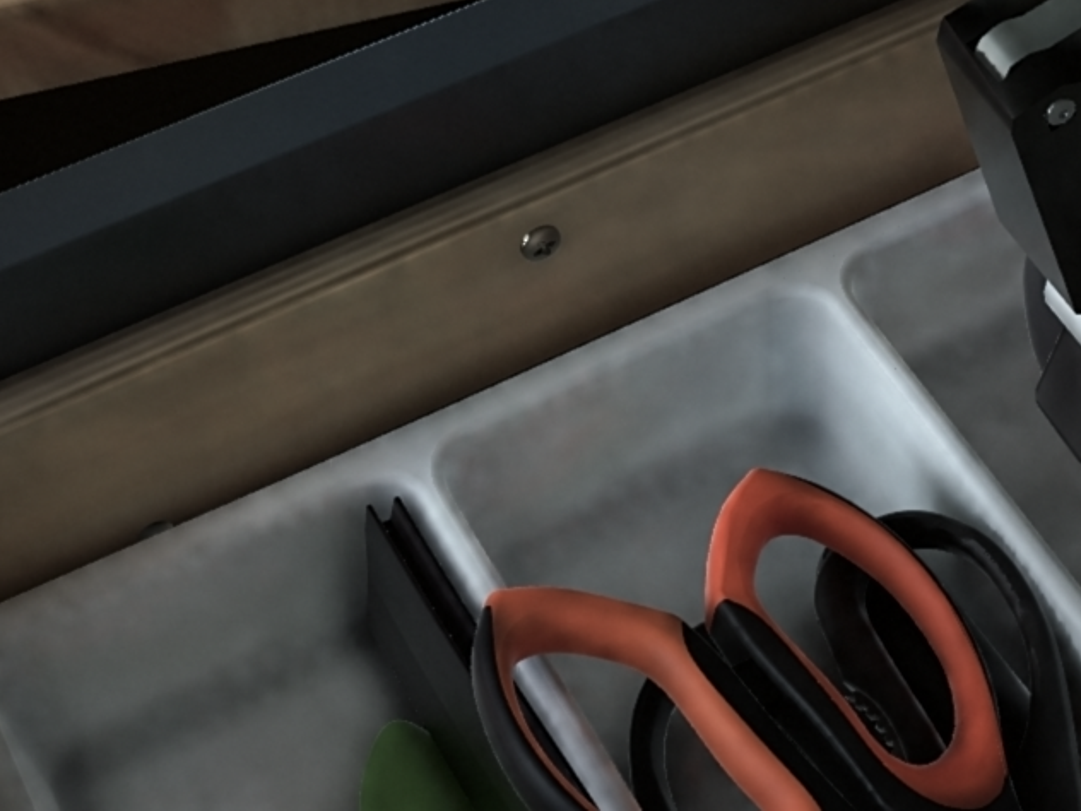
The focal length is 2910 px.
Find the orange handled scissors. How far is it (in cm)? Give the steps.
Position in the image: (765, 500)
Edge pixels: (473, 639), (974, 639)
Apparent span = 974 - 473 = 501 px
Actual span: about 9.2 cm
Distance = focal length * actual span / apparent span = 2910 * 9.2 / 501 = 53.4 cm
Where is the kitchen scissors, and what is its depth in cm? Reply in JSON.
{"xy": [1052, 729], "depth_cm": 52.9}
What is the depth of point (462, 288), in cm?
57.1
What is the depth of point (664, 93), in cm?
58.3
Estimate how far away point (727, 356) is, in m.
0.601
